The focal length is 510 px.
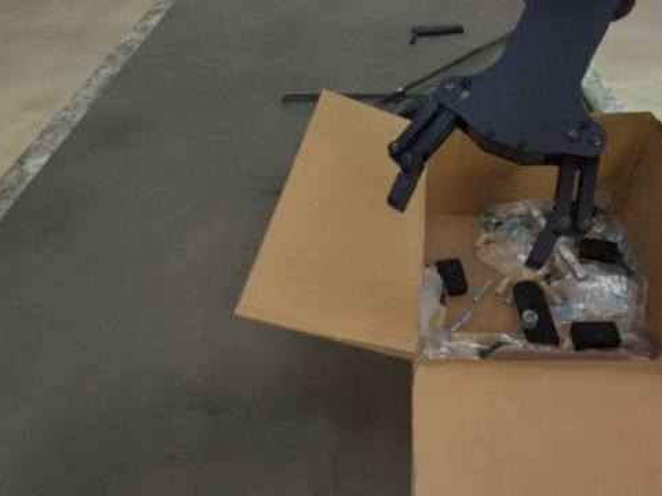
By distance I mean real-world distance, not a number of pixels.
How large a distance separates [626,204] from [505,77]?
0.41 metres

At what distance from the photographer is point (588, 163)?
0.26 meters

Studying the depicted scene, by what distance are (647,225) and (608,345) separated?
0.15m

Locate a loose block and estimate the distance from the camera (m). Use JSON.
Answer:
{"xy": [610, 339], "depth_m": 0.458}

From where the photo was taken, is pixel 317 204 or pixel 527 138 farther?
pixel 317 204

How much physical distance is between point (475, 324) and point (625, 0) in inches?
13.16

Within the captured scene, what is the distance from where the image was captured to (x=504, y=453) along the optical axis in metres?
0.33

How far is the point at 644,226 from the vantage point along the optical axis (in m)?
0.53

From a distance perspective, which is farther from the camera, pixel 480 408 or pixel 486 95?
pixel 480 408

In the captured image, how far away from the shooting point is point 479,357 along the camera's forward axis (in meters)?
0.48

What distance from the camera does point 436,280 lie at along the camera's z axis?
0.53m

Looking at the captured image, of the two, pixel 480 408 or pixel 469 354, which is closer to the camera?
pixel 480 408

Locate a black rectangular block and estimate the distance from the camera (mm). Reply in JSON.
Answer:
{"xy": [455, 269], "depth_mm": 562}

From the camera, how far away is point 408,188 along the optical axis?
0.28 metres

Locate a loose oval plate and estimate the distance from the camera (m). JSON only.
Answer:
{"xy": [531, 291], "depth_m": 0.534}

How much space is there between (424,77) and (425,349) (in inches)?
22.49

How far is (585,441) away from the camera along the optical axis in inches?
12.78

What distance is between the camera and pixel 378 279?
0.40m

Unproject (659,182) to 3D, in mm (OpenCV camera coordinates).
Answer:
(325, -65, 498)

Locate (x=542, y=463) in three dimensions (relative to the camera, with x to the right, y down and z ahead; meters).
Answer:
(0.135, 0.138, 0.324)
